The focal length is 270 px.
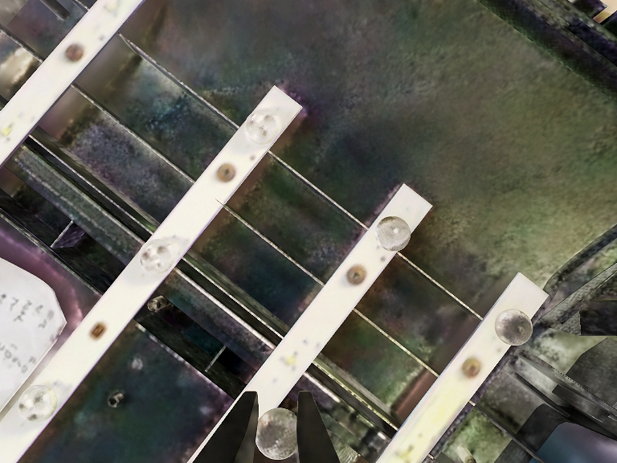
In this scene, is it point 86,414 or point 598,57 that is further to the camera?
point 86,414

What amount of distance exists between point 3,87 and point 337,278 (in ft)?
0.645

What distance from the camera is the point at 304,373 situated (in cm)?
12.2

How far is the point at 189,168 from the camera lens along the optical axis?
13.7 cm

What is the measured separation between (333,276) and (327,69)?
0.097 meters

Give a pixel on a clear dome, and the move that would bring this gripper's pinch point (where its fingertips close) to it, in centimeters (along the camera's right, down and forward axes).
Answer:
[516,332], offset (9.9, -1.3, 2.6)

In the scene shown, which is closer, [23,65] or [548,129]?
[548,129]

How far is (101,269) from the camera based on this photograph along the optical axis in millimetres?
137

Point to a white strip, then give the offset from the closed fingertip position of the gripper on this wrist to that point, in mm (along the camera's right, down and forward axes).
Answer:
(445, 404), offset (72, 21, 31)

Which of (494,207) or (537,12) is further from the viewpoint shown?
(494,207)

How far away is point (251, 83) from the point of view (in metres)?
0.134

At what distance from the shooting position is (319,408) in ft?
0.402

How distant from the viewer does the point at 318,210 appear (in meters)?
0.135

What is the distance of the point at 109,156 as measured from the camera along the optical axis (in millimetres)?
138

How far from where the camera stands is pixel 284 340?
0.396 feet

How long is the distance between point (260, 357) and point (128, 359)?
60 mm

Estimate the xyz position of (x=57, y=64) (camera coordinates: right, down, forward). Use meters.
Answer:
(-0.116, -0.077, 0.124)

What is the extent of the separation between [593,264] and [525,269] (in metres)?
0.026

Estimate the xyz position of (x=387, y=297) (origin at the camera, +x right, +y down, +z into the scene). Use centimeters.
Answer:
(3.9, 3.2, 13.3)
